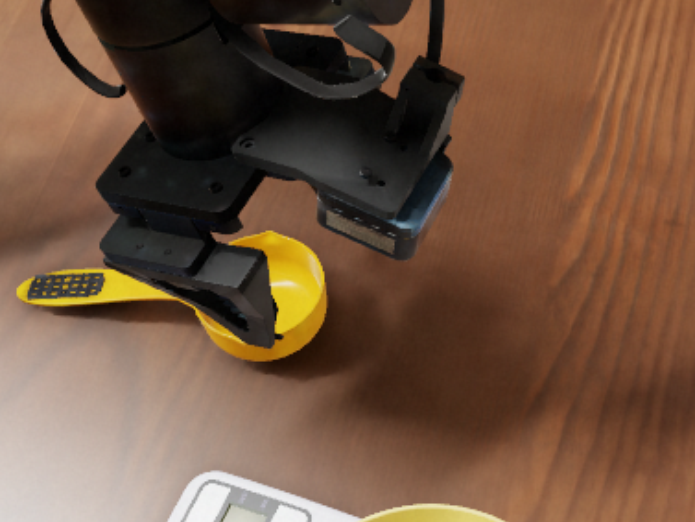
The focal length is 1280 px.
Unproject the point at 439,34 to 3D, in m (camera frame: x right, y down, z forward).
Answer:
(0.036, -0.086, 0.498)

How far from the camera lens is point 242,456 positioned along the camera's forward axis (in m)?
0.63

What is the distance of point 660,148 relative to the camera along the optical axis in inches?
29.15

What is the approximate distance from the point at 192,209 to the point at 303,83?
7.5 cm

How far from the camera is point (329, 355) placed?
2.167 feet

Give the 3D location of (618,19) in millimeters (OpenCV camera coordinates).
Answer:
(169, -151, 799)

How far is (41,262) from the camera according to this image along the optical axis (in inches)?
27.22

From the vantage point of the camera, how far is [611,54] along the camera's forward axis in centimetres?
78.2

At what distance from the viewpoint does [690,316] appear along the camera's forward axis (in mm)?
674

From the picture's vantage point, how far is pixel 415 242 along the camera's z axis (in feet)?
1.65

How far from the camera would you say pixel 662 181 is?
726 millimetres

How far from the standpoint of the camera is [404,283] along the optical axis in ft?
2.25

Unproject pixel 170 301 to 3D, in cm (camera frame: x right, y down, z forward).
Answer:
(-8.9, 2.1, 67.8)

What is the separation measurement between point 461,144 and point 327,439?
20.2 centimetres
